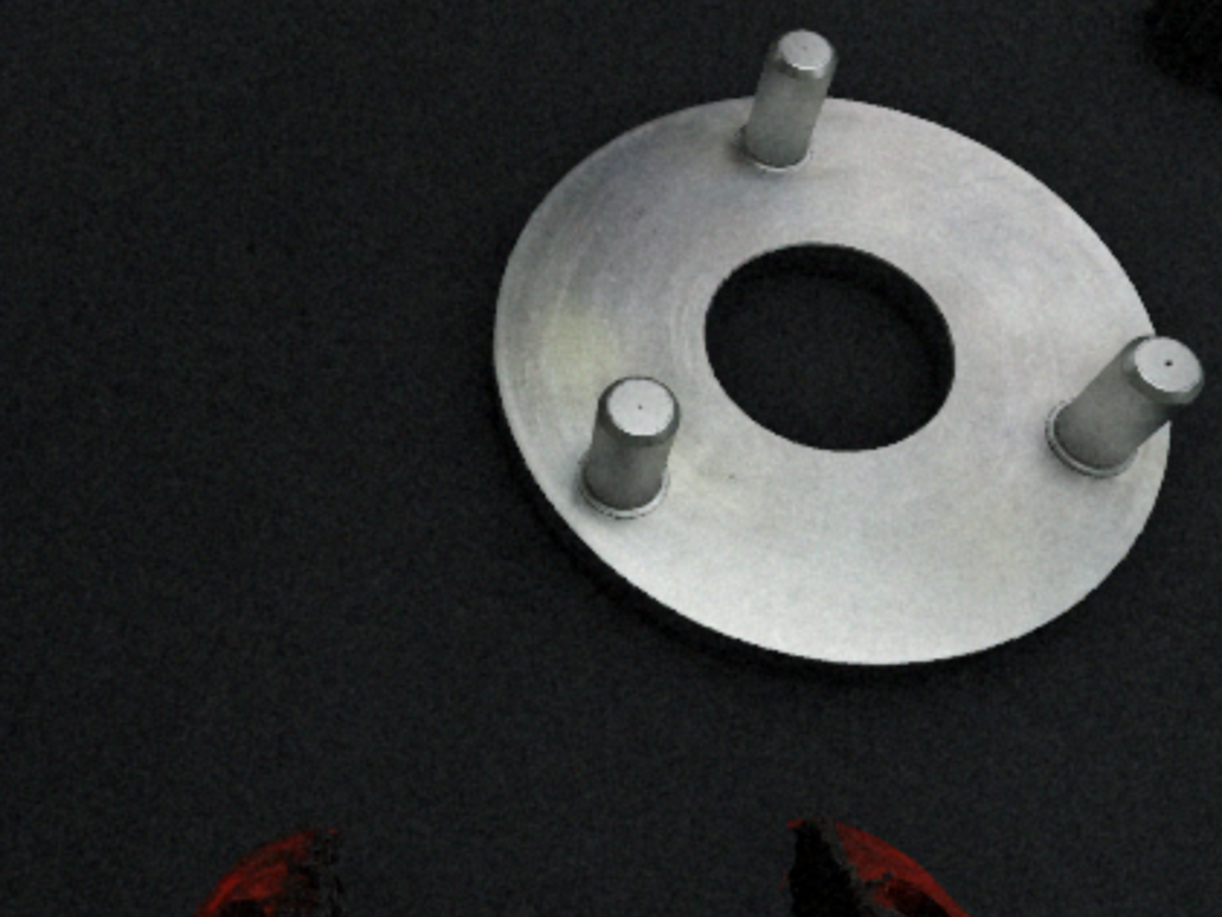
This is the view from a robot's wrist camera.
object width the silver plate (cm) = 13.6
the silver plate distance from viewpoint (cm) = 21.5
